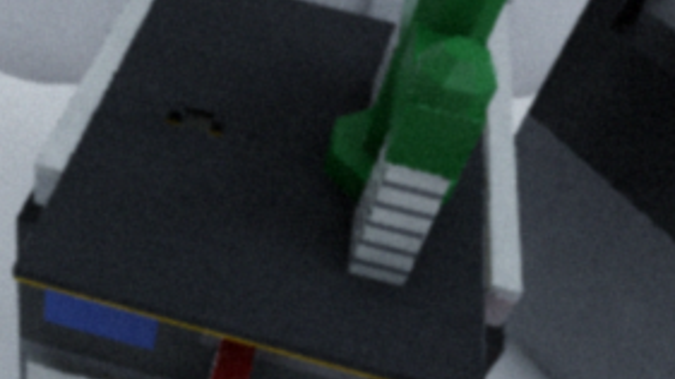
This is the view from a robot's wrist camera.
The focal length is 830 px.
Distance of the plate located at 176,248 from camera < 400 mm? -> yes
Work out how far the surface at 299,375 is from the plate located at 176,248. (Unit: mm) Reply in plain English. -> The vector from the surface at 299,375 to the plate located at 176,248 has a length of 69 mm.
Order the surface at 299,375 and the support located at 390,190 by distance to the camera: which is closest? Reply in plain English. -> When the surface at 299,375 and the support located at 390,190 are compared by distance to the camera, the closer is the support located at 390,190.
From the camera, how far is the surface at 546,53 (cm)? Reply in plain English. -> From the lens, the surface at 546,53 is about 60 cm away.
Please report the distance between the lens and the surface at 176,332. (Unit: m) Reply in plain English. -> Seen from the camera, the surface at 176,332 lies at a depth of 0.22 m.
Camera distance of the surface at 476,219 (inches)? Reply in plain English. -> From the viewpoint of this photo, the surface at 476,219 is 8 in away.
